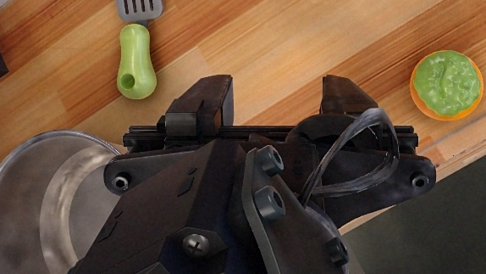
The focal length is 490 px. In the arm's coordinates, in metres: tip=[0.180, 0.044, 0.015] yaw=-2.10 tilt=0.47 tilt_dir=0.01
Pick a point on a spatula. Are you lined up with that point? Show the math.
Spatula: pixel (137, 55)
Spot straight below the gripper: (316, 102)
Offset right in the picture ~ -0.111 m
Offset up in the picture ~ 0.030 m
Picture right, in the arm's axes = (cos(yaw), sin(yaw)) = (cos(-2.10), sin(-2.10)) = (-0.505, -0.863)
Picture up, in the arm's axes = (-sin(yaw), cos(yaw)) = (0.863, -0.505)
Move = offset right * picture right + offset up * picture up = -0.111 * (-0.505, -0.863) + 0.030 * (0.863, -0.505) = (0.082, 0.081) m
New position = tip + move = (0.180, 0.044) + (0.082, 0.081) = (0.262, 0.125) m
Length of the move = sqrt(0.082**2 + 0.081**2) = 0.115 m
Lined up (within 0.02 m)? 0.115 >= 0.02, so no
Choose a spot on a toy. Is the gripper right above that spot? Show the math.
Toy: pixel (451, 91)
Spot straight below the gripper: (316, 102)
Offset right in the picture ~ 0.075 m
Offset up in the picture ~ 0.004 m
Picture right, in the arm's axes = (cos(yaw), sin(yaw)) = (cos(-2.10), sin(-2.10)) = (-0.505, -0.863)
Picture up, in the arm's axes = (-sin(yaw), cos(yaw)) = (0.863, -0.505)
Move = offset right * picture right + offset up * picture up = 0.075 * (-0.505, -0.863) + 0.004 * (0.863, -0.505) = (-0.034, -0.067) m
New position = tip + move = (0.180, 0.044) + (-0.034, -0.067) = (0.146, -0.023) m
Length of the move = sqrt((-0.034)**2 + (-0.067)**2) = 0.075 m
Lined up (within 0.02 m)? 0.075 >= 0.02, so no
